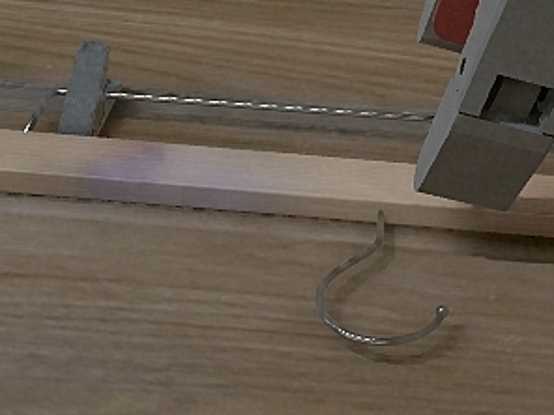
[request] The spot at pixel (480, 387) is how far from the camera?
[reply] 289 millimetres.
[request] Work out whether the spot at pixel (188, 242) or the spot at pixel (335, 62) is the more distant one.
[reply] The spot at pixel (335, 62).
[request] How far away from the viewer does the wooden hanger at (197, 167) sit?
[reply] 364 millimetres.
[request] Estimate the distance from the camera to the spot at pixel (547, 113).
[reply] 270 millimetres.
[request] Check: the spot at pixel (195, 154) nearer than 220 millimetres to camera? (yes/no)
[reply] No.
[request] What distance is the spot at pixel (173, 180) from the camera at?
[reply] 357 millimetres.
